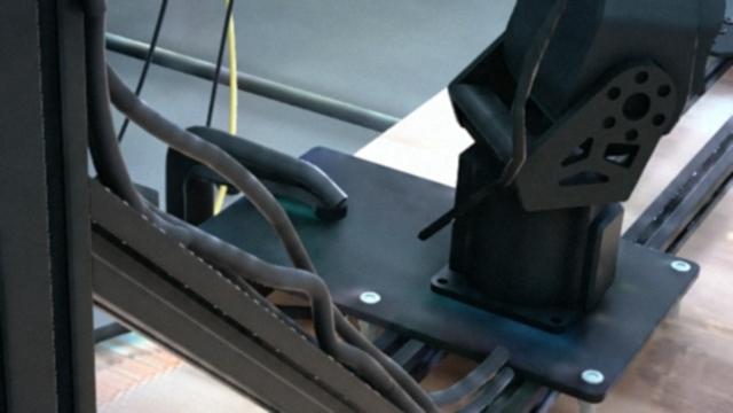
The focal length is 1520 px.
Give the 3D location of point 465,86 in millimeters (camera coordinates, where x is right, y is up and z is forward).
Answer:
(43, 52, 664)

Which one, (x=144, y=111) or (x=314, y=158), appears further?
(x=314, y=158)

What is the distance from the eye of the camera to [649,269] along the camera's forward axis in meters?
0.70

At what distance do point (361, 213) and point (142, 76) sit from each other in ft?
2.16

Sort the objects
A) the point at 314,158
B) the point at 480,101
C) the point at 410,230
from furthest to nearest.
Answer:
the point at 314,158
the point at 410,230
the point at 480,101

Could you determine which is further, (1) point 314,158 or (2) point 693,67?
(1) point 314,158

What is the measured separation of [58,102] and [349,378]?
0.18 m

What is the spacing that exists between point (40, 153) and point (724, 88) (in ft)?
2.36

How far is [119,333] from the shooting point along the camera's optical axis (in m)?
0.66

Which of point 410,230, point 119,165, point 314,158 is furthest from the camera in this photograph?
point 314,158

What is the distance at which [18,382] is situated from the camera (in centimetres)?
30.2

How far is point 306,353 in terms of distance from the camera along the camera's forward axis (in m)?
0.41

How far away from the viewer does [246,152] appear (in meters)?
0.73

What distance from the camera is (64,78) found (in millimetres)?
287

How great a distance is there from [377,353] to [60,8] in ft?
0.78

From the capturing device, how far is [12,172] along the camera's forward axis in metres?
0.28

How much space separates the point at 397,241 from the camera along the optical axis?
27.80 inches

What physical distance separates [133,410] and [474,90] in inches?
7.88

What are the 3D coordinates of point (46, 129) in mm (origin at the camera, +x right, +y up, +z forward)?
(-62, 15, 295)

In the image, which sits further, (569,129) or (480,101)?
(480,101)

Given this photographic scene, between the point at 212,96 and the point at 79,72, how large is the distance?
1193mm

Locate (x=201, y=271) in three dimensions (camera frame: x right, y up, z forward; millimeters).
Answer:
(-38, -15, 352)

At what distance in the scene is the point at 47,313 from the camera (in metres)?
0.30
